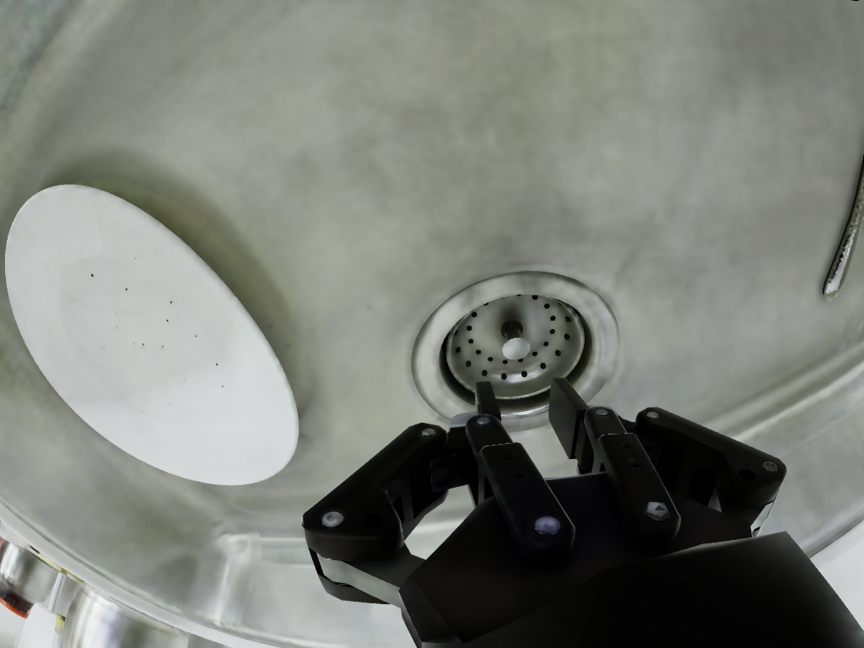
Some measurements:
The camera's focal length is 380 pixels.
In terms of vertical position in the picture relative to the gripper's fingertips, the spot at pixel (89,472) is further down.
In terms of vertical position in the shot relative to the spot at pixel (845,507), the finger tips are further up.
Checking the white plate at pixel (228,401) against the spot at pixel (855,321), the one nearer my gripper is the white plate.
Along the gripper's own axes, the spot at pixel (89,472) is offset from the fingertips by 34.2 centimeters left, 10.3 centimeters down and 0.7 centimeters forward.
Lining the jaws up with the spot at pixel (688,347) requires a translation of 10.8 centimeters right and 1.7 centimeters up.
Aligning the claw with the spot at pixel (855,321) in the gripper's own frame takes 29.6 centimeters right and 3.8 centimeters up.
